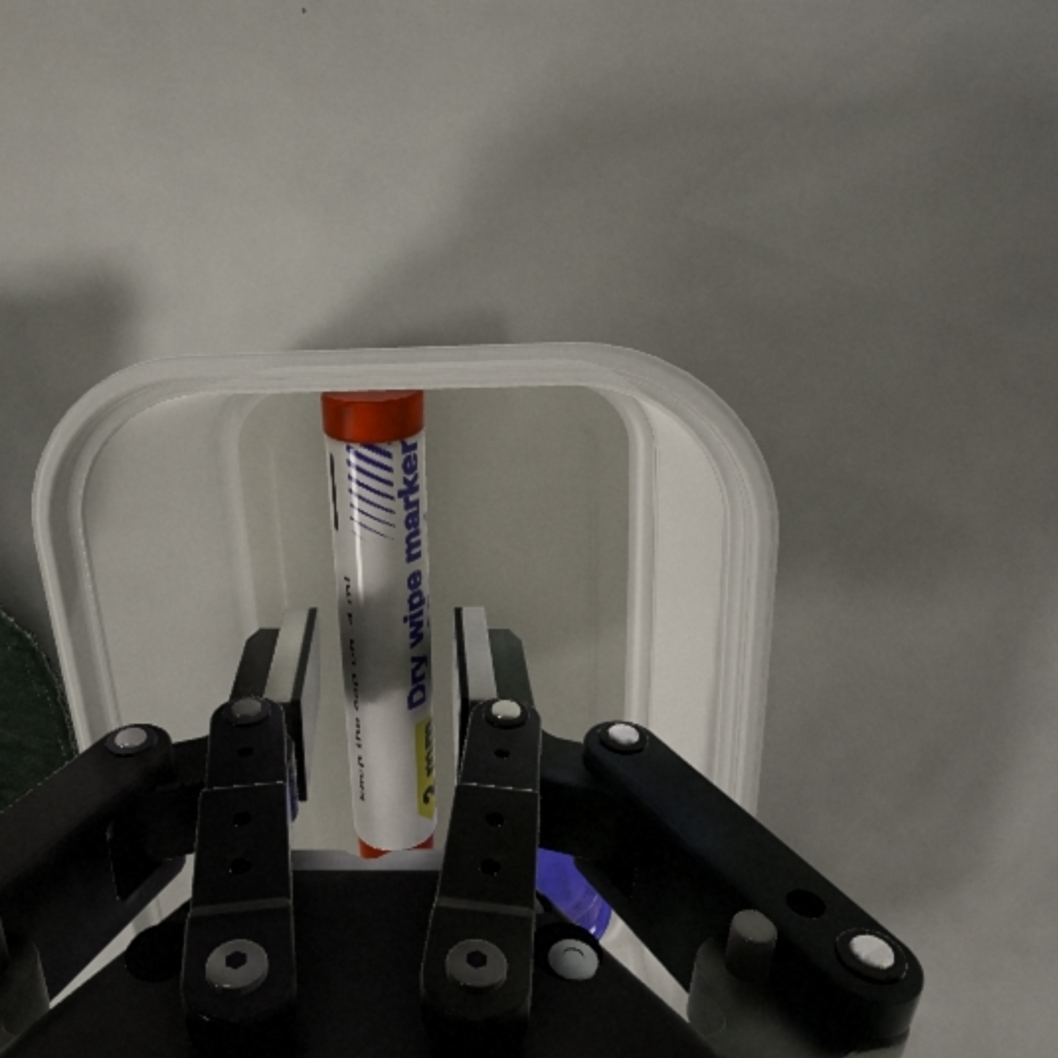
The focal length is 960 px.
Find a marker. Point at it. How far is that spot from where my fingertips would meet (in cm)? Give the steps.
Where the fingertips would meet: at (385, 644), depth ≈ 20.2 cm
Marker: at (388, 639), depth ≈ 18.7 cm
Ahead = object depth - fingertip depth = 18.7 - 20.2 = -1.5 cm
Right of the fingertips ≈ 0.1 cm
Down from the fingertips ≈ -0.2 cm
Distance = √(ahead² + right² + down²) = √((-1.5)² + 0.1² + (-0.2)²) = 1.5 cm
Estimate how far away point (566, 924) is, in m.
0.119
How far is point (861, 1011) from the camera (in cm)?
10.9
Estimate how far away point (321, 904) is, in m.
0.122
